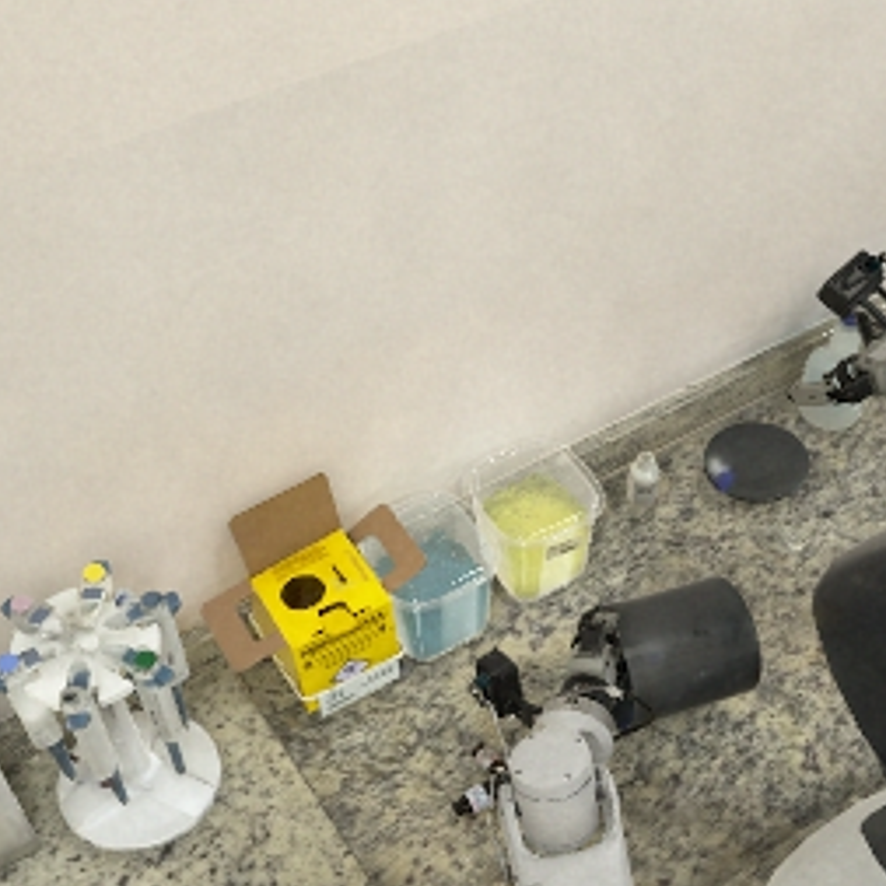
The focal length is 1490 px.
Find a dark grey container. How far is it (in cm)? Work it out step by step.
Location: (709, 642)
Opposite edges: (667, 588), (700, 706)
Apparent size = sqrt((700 - 667)**2 + (706 - 588)**2) = 123 px
True size ~ 13.2 cm
Distance from the camera = focal length * true size / apparent size = 1490 * 13.2 / 123 = 159.9 cm
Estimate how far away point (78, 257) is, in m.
1.21
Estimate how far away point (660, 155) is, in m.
1.56
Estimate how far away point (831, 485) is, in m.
1.92
